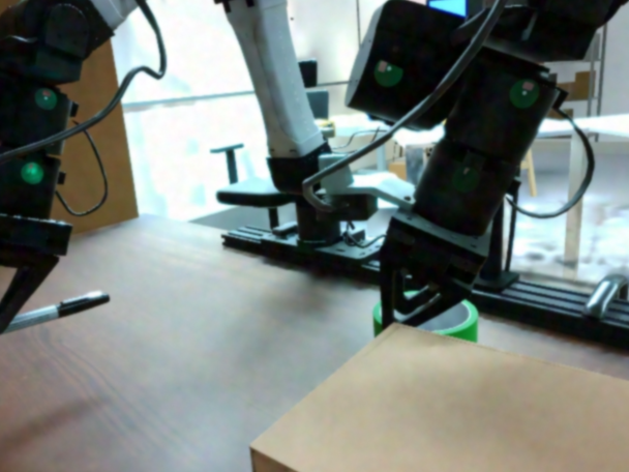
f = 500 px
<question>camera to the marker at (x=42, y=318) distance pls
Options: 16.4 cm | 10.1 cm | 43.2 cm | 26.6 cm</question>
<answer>43.2 cm</answer>
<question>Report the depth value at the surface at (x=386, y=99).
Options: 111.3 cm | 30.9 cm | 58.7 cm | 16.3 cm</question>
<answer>30.9 cm</answer>
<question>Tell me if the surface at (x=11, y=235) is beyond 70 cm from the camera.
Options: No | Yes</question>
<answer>No</answer>
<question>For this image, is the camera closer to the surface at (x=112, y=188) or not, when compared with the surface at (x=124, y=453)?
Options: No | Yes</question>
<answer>No</answer>
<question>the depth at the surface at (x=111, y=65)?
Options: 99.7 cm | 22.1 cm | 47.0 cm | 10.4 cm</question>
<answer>99.7 cm</answer>
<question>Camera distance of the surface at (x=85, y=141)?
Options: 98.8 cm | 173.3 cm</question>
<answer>98.8 cm</answer>
